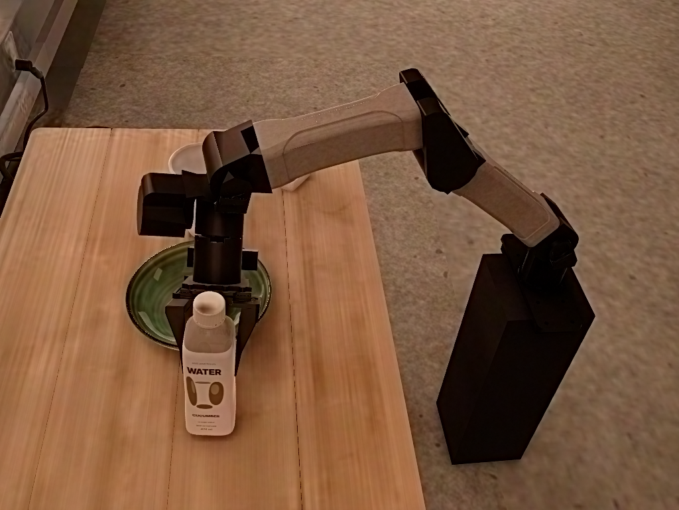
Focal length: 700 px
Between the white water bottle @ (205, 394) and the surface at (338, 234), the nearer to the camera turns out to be the white water bottle @ (205, 394).
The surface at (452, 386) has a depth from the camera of 1.34 metres.
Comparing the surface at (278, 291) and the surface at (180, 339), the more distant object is the surface at (278, 291).
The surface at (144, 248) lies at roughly 1.09 metres from the camera.
